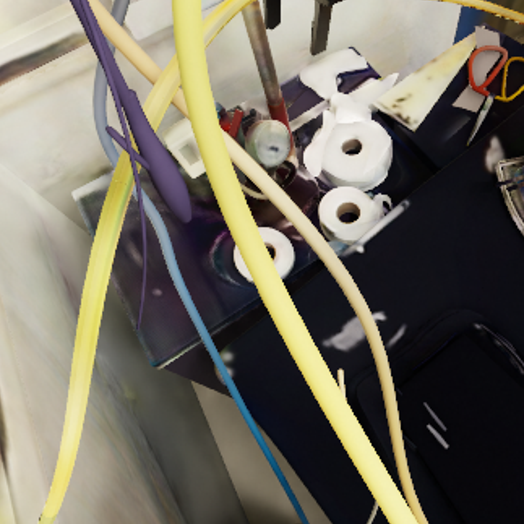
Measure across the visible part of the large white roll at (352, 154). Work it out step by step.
True span ~ 11.0 cm
Opposite edges: (324, 153), (392, 157)
Span in the image = sqrt((392 - 324)**2 + (157 - 153)**2) = 68 px
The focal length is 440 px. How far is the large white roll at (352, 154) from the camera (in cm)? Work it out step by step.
Distance from the camera = focal length * true span / span in the image = 440 * 11.0 / 68 = 71.2 cm
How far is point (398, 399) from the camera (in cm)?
51.5
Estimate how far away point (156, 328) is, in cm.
66.1
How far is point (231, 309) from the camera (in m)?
0.661
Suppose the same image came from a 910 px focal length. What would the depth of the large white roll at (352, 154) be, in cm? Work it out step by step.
Distance from the camera = focal length * true span / span in the image = 910 * 11.0 / 68 = 147.2 cm
